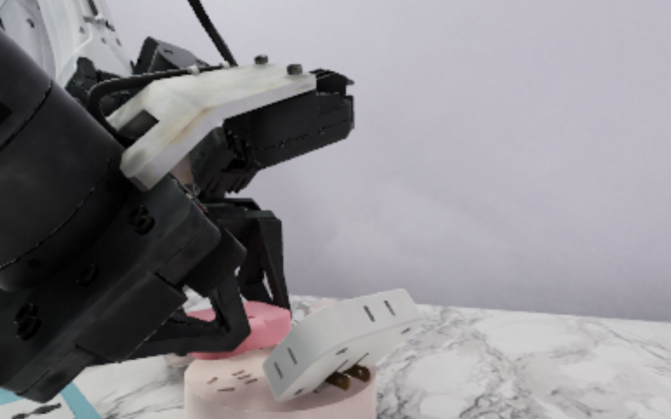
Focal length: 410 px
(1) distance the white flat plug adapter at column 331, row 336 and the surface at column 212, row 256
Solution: ~0.056 m
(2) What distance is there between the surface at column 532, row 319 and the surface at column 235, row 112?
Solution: ~0.395 m
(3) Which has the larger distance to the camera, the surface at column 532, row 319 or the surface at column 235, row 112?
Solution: the surface at column 532, row 319
